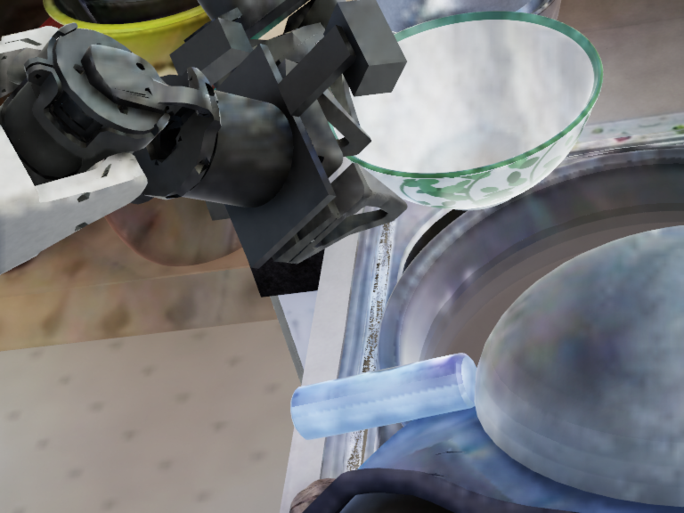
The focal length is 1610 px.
Subtracting the depth of the point at (20,259) from that of the point at (461,124) gives 37.2 cm.
The depth of the point at (31,209) is 71.9 cm.
From the look of it, the point at (579,509) is 49.0 cm from the camera.
The point at (380,6) is at a depth of 137.2 cm.
The point at (671,460) lies at roughly 47.4 cm from the camera.
